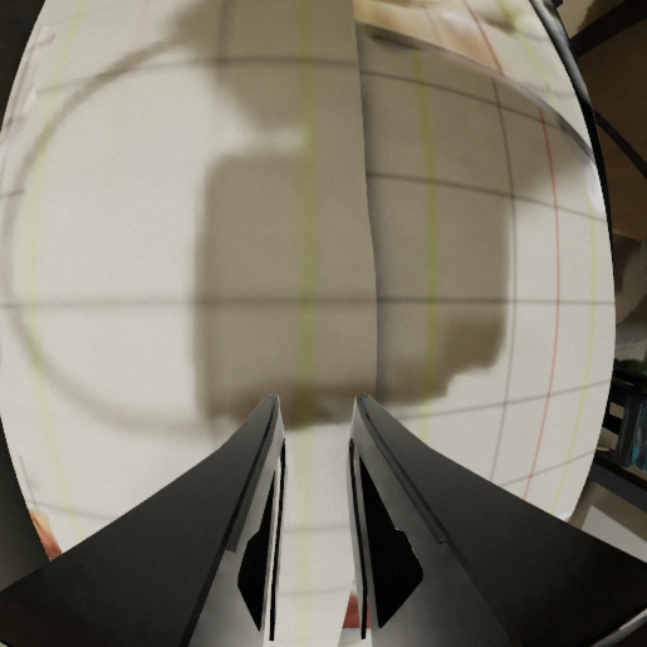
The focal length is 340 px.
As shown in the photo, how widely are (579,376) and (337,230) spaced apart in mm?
138

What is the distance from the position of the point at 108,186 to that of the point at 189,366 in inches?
2.54

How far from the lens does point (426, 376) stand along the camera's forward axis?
4.65 inches

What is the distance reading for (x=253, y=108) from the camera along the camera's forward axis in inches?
3.70

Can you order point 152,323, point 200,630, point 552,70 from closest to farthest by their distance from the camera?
point 200,630
point 152,323
point 552,70

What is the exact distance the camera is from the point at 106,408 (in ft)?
0.318

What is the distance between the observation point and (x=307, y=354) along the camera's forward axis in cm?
10.6

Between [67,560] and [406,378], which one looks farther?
[406,378]

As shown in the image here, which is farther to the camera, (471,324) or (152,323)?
(471,324)

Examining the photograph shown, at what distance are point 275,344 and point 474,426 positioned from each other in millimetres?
86

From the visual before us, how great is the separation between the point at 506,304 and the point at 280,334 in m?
0.087

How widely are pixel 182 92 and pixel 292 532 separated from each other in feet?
0.528

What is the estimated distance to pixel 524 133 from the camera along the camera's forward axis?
0.117 meters

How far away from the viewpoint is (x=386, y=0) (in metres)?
0.099

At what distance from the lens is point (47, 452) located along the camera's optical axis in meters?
0.095

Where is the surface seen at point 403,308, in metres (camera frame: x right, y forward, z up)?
(0.027, 0.114, 0.005)

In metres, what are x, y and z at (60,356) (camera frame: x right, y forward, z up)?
(-0.089, 0.092, -0.012)

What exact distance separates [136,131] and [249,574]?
0.130 m

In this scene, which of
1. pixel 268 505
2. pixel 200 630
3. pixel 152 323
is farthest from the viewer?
pixel 152 323

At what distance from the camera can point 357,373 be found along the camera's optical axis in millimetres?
109

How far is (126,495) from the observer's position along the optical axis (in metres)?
0.101

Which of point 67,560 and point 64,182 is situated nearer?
point 67,560

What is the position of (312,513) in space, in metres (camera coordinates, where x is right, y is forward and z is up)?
(-0.003, 0.113, -0.069)
